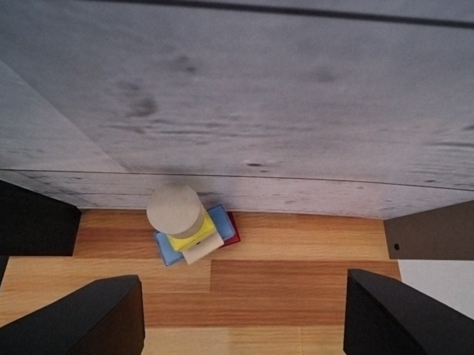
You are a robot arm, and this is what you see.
Determine how far the end effector tips are from the natural wood cylinder. Measure in inches. Round it. Return JSON.
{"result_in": 3}

How much reach is still needed along the approach axis to get level with the spot at pixel (x=339, y=249) (inches)? Round it. Return JSON.
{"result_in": 7}

Check whether the end effector's approach axis comes within 2 in of the spot at pixel (x=193, y=198). Return JSON.
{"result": true}

Find the left/right offset of the spot at pixel (x=150, y=297) relative to the tips of the gripper. Measure in inches. Round it. Return JSON. Use signs: + is right.
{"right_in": -3}

Advance the TCP 5.5 in along its approach direction: would it remain short of the spot at pixel (x=193, y=198)? Return JSON.
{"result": false}

